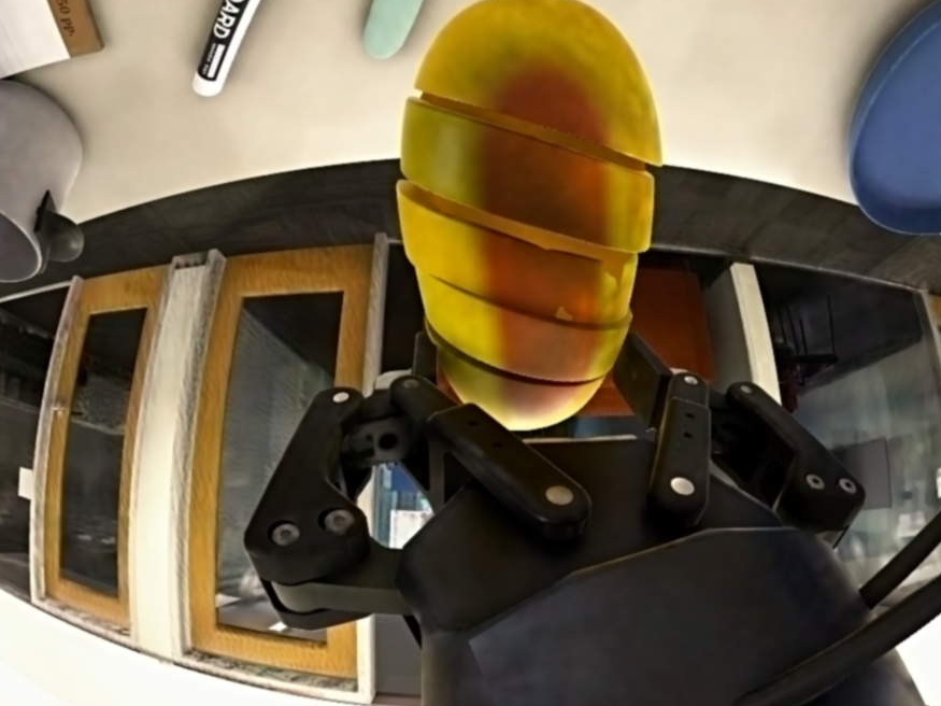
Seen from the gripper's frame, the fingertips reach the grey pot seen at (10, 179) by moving 26.6 cm left, 10.2 cm up and 2.4 cm forward.
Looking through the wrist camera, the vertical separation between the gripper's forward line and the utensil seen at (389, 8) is 14.3 cm up.
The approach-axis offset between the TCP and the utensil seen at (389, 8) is 5.2 cm.
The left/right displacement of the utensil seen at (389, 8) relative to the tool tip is 5.4 cm left.
